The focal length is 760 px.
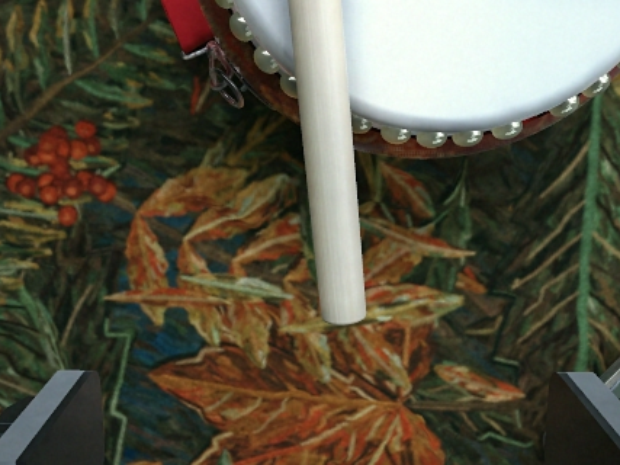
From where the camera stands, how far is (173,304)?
1.246 ft

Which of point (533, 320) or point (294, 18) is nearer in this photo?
point (294, 18)

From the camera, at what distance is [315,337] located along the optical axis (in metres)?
0.384

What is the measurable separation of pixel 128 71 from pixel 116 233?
78 mm

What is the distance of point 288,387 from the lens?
0.390 meters

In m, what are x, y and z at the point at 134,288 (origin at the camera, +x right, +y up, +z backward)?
(-0.088, -0.028, -0.378)

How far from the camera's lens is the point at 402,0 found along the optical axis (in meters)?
0.239

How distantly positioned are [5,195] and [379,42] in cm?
21.6

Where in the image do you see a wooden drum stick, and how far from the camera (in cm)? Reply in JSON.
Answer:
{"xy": [320, 76], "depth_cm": 22.8}

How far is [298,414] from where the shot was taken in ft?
1.291

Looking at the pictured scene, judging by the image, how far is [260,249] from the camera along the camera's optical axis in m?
0.374

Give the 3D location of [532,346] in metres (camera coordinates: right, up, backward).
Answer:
(0.113, -0.058, -0.386)

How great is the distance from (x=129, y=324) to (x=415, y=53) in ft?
0.706

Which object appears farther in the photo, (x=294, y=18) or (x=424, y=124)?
(x=424, y=124)

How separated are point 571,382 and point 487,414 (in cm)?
27.2

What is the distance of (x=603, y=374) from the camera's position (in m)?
0.384

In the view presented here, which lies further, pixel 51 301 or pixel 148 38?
pixel 51 301

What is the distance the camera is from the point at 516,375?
1.277ft
